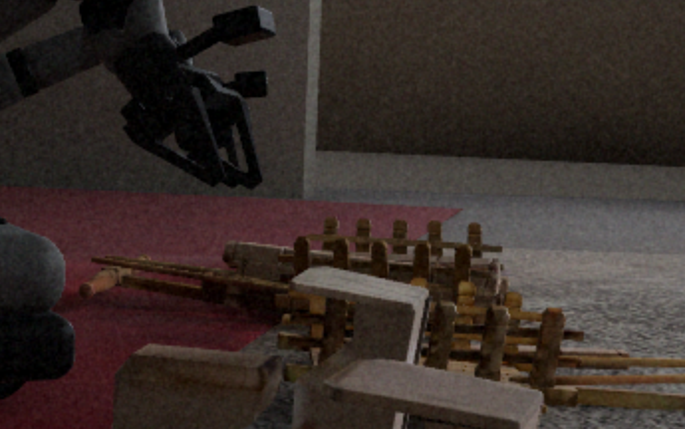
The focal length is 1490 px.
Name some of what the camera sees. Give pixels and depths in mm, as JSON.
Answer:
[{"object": "yellow wooden toy cart", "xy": [445, 352], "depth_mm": 1582}]

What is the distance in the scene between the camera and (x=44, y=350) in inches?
60.99

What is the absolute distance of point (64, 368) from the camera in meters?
1.564

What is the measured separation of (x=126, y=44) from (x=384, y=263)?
3.067 feet

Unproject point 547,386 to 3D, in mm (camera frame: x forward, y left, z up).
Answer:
(1602, -220, -185)

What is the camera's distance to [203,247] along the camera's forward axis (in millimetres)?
3312

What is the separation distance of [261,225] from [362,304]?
267.2 cm

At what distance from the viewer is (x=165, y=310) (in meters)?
2.313

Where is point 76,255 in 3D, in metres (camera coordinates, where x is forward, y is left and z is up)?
(3.033, 0.543, -0.083)

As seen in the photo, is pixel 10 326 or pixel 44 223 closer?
pixel 10 326

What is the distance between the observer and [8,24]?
1308mm

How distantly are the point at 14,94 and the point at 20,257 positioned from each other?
44.8cm

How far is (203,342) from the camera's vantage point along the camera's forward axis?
2.030m

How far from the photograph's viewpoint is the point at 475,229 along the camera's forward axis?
93.19 inches

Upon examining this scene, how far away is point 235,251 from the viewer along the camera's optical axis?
7.513 feet

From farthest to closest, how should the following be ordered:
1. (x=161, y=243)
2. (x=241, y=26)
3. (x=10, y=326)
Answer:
1. (x=161, y=243)
2. (x=10, y=326)
3. (x=241, y=26)

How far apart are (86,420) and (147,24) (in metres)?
0.470

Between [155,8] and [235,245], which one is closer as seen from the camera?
[155,8]
